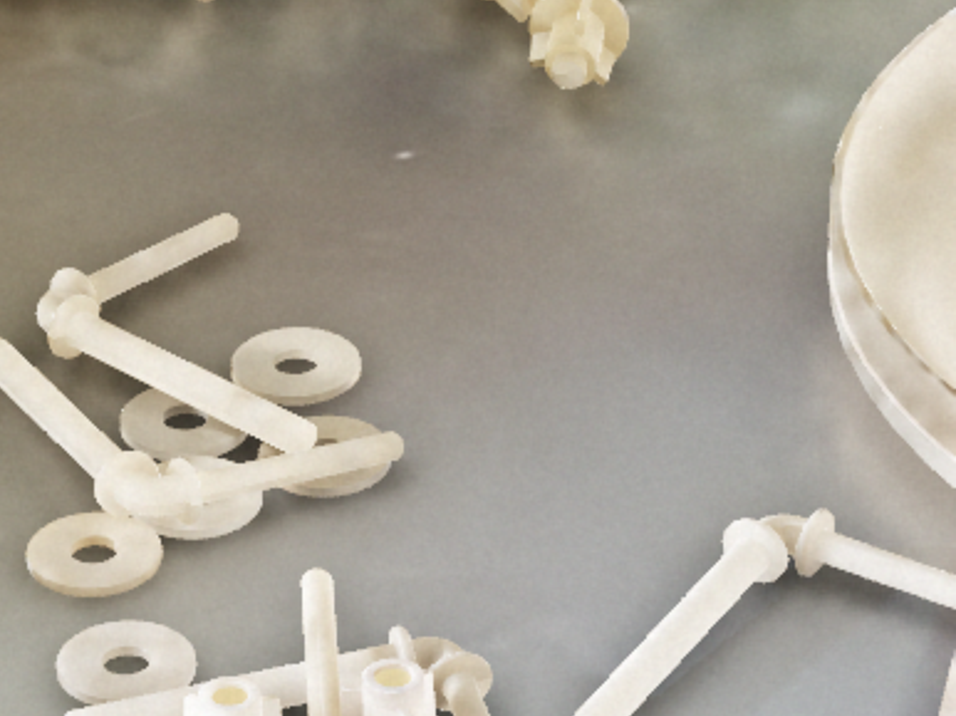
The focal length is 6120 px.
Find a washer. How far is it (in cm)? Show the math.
Location: (87, 687)
Edges: (57, 674), (190, 645)
Size in the image = sqrt((190 - 57)**2 + (674 - 645)**2) = 136 px
Actual size ~ 2.9 cm
Distance from the camera = focal length * actual size / size in the image = 6120 * 2.9 / 136 = 130.5 cm
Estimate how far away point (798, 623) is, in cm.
127.1
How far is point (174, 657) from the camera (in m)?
1.26
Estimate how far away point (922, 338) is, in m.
1.34
